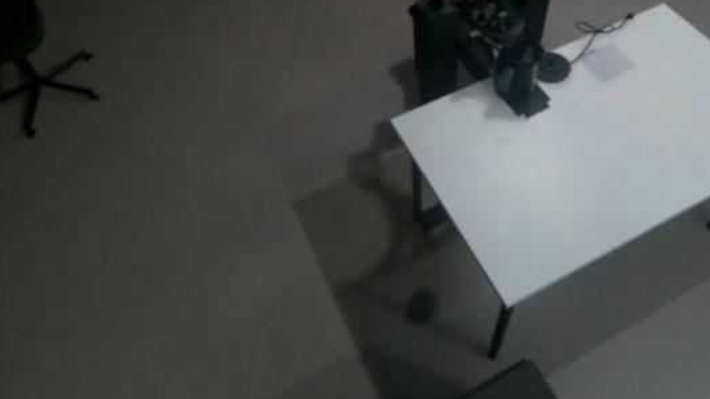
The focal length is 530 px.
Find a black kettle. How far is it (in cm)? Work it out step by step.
Position in the image: (526, 55)
Opposite edges: (489, 71), (538, 52)
Size in the image = sqrt((538 - 489)**2 + (71 - 52)**2) = 53 px
Real size ~ 18.8 cm
Distance = focal length * real size / size in the image = 530 * 18.8 / 53 = 188.0 cm
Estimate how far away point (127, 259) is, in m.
2.462
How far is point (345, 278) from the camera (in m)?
2.362
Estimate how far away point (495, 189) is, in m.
1.724
